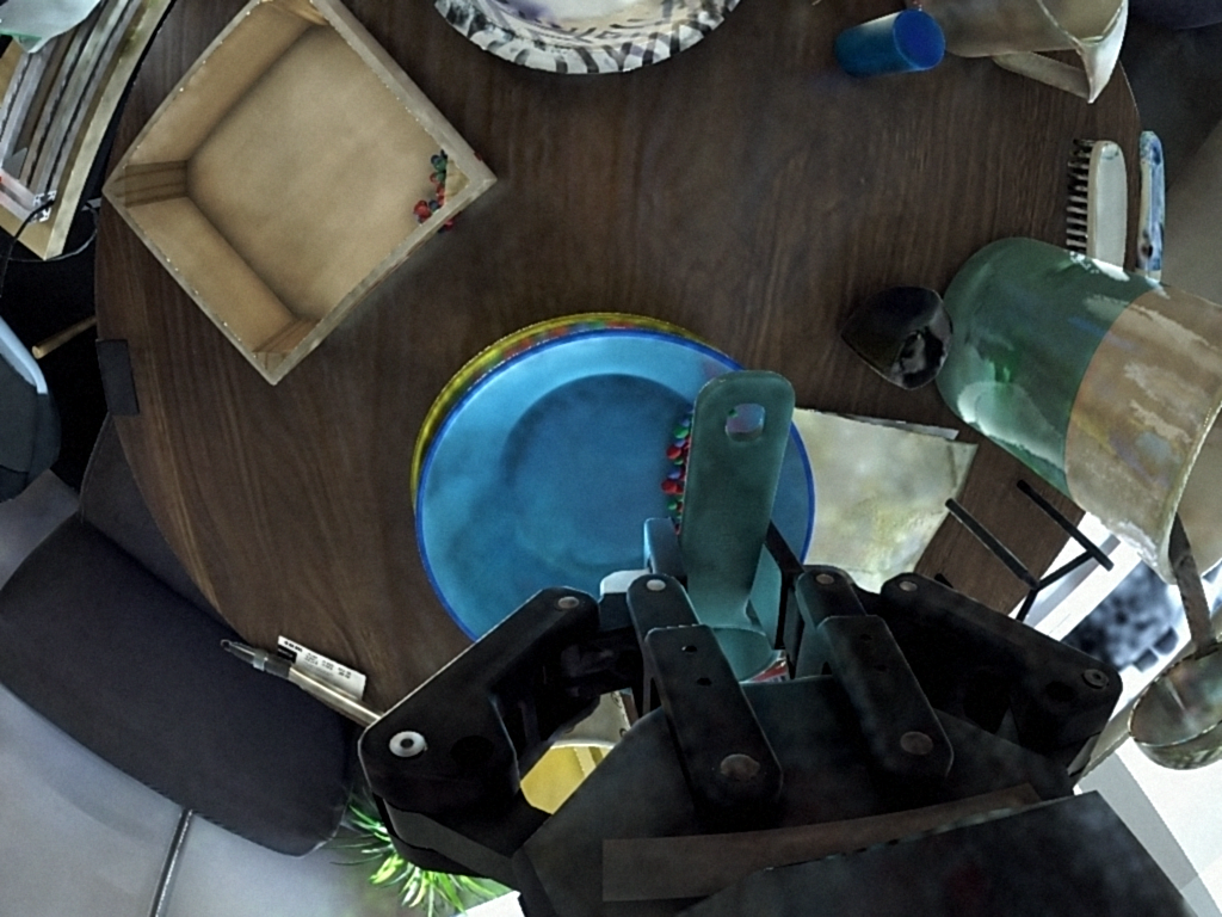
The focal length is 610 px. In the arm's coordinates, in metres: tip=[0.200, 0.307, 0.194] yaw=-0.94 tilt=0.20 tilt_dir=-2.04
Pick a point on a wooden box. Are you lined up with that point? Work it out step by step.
Wooden box: pixel (301, 237)
Where the gripper would land: (636, 377)
Offset right in the image ≈ -0.166 m
Offset up in the image ≈ 0.079 m
Image right, in the arm's axes = (cos(yaw), sin(yaw)) = (cos(-0.94), sin(-0.94)) = (0.590, -0.808)
Image up, in the arm's axes = (-sin(yaw), cos(yaw)) = (0.808, 0.590)
Move = offset right × image right + offset up × image up = -0.166 × (0.590, -0.808) + 0.079 × (0.808, 0.590) = (-0.034, 0.181) m
Goal = tip + move = (0.200, 0.307) + (-0.034, 0.181) = (0.166, 0.488) m
Distance to move = √((-0.034)² + 0.181²) = 0.184 m
Lined up (within 0.02 m)? 0.184 ≥ 0.02, so no
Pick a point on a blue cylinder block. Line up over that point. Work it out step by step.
Blue cylinder block: pixel (906, 47)
Where the gripper would land: (636, 377)
Offset right in the image ≈ 0.116 m
Offset up in the image ≈ 0.168 m
Image right, in the arm's axes = (cos(yaw), sin(yaw)) = (cos(-0.94), sin(-0.94)) = (0.590, -0.808)
Image up, in the arm's axes = (-sin(yaw), cos(yaw)) = (0.808, 0.590)
Move = offset right × image right + offset up × image up = 0.116 × (0.590, -0.808) + 0.168 × (0.808, 0.590) = (0.204, 0.005) m
Goal = tip + move = (0.200, 0.307) + (0.204, 0.005) = (0.404, 0.312) m
Distance to move = √(0.204² + 0.005²) = 0.204 m
Lined up already (within 0.02 m)? 0.204 ≥ 0.02, so no
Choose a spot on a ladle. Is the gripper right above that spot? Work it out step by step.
Ladle: pixel (339, 683)
Where the gripper would land: (636, 377)
Offset right in the image ≈ -0.218 m
Offset up in the image ≈ -0.236 m
Image right, in the arm's axes = (cos(yaw), sin(yaw)) = (cos(-0.94), sin(-0.94)) = (0.590, -0.808)
Image up, in the arm's axes = (-sin(yaw), cos(yaw)) = (0.808, 0.590)
Move = offset right × image right + offset up × image up = -0.218 × (0.590, -0.808) + (-0.236) × (0.808, 0.590) = (-0.319, 0.037) m
Goal = tip + move = (0.200, 0.307) + (-0.319, 0.037) = (-0.119, 0.344) m
Distance to move = √((-0.319)² + 0.037²) = 0.321 m
Lined up (within 0.02 m)? 0.321 ≥ 0.02, so no
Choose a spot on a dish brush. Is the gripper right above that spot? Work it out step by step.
Dish brush: pixel (1104, 248)
Where the gripper would land: (636, 377)
Offset right in the image ≈ 0.314 m
Offset up in the image ≈ 0.088 m
Image right, in the arm's axes = (cos(yaw), sin(yaw)) = (cos(-0.94), sin(-0.94)) = (0.590, -0.808)
Image up, in the arm's axes = (-sin(yaw), cos(yaw)) = (0.808, 0.590)
Move = offset right × image right + offset up × image up = 0.314 × (0.590, -0.808) + 0.088 × (0.808, 0.590) = (0.256, -0.202) m
Goal = tip + move = (0.200, 0.307) + (0.256, -0.202) = (0.456, 0.105) m
Distance to move = √(0.256² + (-0.202)²) = 0.326 m
Lined up (within 0.02 m)? 0.326 ≥ 0.02, so no
